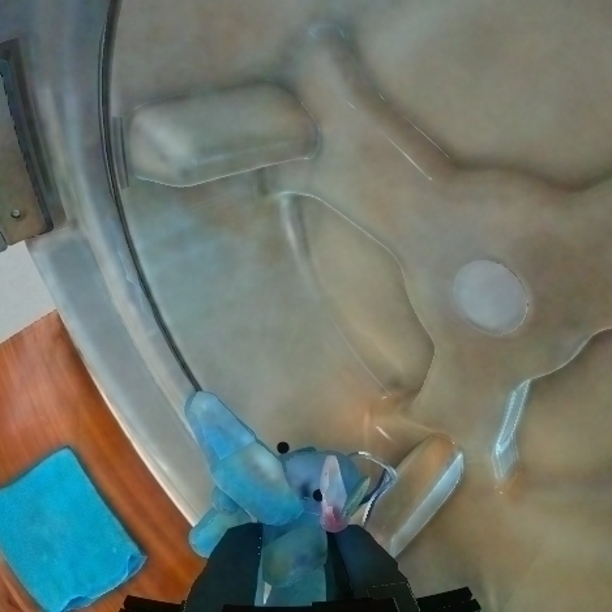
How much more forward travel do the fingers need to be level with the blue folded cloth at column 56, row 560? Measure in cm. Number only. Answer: 6.9
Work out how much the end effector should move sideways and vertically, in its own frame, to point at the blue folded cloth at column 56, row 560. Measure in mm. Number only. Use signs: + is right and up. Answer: [-170, -104]
